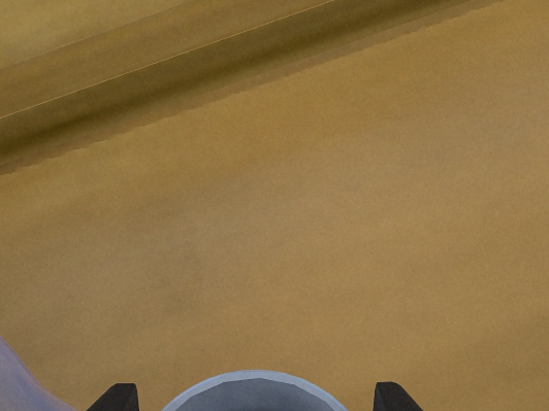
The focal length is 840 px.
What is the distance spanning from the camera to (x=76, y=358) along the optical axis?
0.309 meters

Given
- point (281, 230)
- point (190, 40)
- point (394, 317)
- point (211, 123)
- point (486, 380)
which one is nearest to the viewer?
point (486, 380)

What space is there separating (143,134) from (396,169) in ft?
0.391

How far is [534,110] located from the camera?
1.059ft

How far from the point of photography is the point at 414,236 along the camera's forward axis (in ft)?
0.988

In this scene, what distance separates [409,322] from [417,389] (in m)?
0.025

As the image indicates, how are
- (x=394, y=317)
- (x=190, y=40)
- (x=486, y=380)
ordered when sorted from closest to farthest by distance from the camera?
1. (x=486, y=380)
2. (x=394, y=317)
3. (x=190, y=40)

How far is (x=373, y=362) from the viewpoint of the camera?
0.274 metres

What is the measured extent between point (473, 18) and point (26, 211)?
0.691 ft

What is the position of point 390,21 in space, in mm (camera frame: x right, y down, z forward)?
(51, -82, 373)

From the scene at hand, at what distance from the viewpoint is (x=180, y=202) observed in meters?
0.344

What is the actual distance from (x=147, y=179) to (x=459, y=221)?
135 mm

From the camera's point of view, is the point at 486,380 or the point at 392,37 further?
the point at 392,37

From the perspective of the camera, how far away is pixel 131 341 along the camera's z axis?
0.307 metres

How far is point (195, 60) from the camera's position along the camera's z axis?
369 mm

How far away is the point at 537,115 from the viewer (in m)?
0.321

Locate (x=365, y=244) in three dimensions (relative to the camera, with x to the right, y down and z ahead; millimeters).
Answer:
(33, 14, 305)

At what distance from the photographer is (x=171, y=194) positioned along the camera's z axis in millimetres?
348

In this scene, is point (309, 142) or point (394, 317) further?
point (309, 142)

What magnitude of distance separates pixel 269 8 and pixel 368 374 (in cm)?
15.4

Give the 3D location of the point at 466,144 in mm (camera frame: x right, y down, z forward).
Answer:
(74, -23, 321)

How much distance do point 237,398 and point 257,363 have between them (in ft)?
0.567
